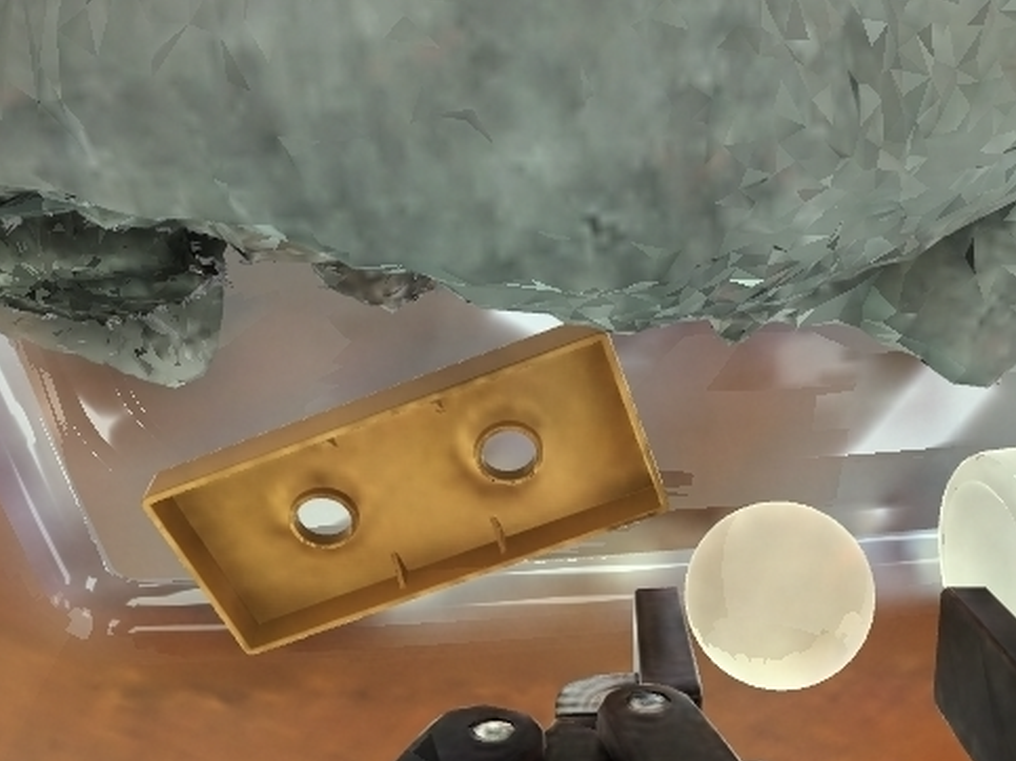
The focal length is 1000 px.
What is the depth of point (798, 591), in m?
0.172
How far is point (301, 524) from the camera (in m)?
0.190
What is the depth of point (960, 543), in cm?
20.0
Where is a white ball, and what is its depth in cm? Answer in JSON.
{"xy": [756, 606], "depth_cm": 17.4}
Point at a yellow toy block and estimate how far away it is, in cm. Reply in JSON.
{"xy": [547, 387], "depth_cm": 18.0}
